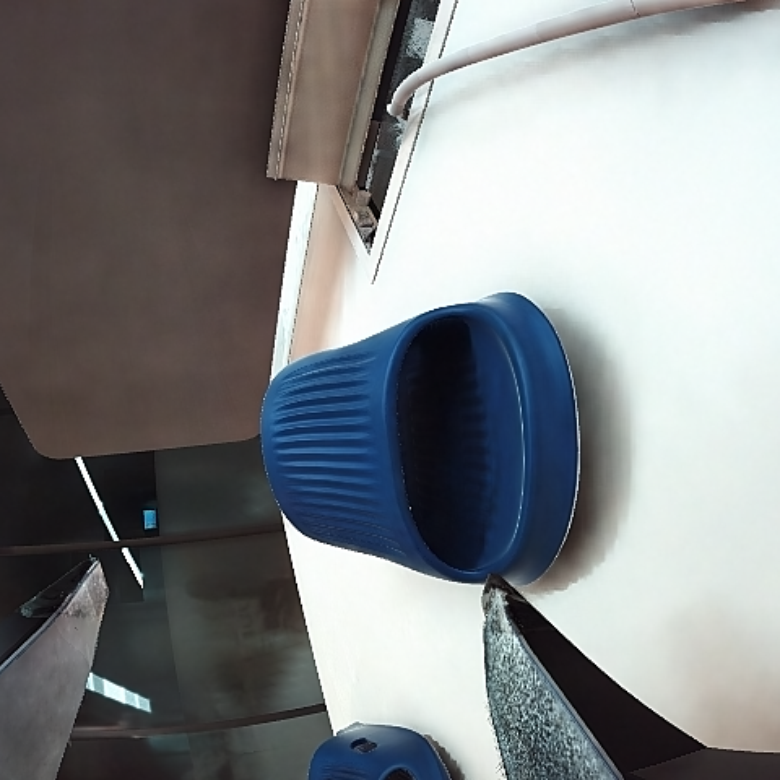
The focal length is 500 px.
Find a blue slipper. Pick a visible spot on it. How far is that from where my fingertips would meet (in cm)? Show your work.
Where the fingertips would meet: pixel (284, 599), depth ≈ 10.1 cm
Blue slipper: pixel (382, 413), depth ≈ 16.9 cm
Ahead = object depth - fingertip depth = 16.9 - 10.1 = 6.8 cm
Right of the fingertips ≈ 2.7 cm
Down from the fingertips ≈ -3.8 cm
Straight-line distance = sqrt(ahead^2 + right^2 + down^2) = sqrt(6.8^2 + 2.7^2 + (-3.8)^2) = 8.2 cm
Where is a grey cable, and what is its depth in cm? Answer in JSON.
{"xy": [602, 20], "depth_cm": 9.4}
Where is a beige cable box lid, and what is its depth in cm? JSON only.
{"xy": [325, 127], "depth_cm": 31.9}
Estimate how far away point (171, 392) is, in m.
0.563
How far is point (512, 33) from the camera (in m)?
0.123
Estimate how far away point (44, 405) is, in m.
0.516
